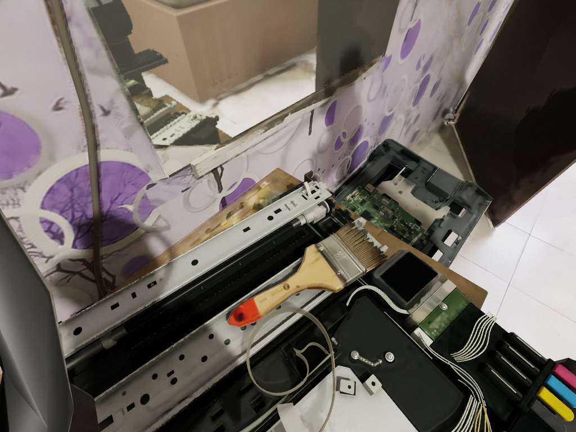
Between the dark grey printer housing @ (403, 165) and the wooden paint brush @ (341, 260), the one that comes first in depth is the wooden paint brush.
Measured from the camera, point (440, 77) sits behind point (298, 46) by 72.1 cm.
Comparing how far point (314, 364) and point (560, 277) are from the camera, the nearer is point (314, 364).
